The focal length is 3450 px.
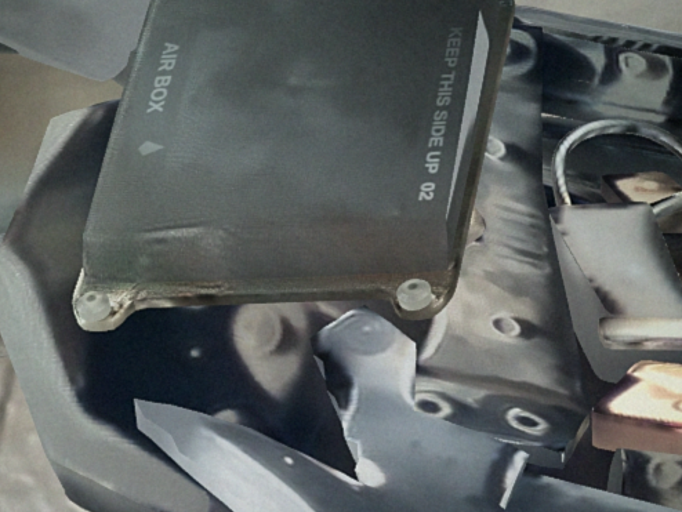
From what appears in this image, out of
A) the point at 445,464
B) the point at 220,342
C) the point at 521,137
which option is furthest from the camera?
the point at 521,137

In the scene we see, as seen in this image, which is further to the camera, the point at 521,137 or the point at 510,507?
the point at 521,137

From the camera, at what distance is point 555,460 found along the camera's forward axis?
40.57 inches

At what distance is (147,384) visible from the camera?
106.9 cm

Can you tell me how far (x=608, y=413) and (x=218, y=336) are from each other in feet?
0.41

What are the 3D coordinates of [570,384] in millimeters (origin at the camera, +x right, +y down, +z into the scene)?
(71, 40, 1066)

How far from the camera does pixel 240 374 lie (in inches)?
42.49

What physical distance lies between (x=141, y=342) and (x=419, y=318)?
9.4 cm

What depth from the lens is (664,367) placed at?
1.11 meters

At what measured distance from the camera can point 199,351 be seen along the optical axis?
1079 mm

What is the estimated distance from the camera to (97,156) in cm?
115.3

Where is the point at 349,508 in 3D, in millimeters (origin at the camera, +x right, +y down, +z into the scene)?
(3, 72, 984)

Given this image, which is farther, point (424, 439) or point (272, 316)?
point (272, 316)

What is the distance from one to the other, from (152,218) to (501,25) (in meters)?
0.14

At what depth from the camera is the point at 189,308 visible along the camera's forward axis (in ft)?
3.56

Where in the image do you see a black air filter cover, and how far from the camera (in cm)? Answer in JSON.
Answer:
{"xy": [268, 117], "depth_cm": 109.6}

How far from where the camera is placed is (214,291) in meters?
1.06

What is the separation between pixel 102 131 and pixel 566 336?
0.18 metres
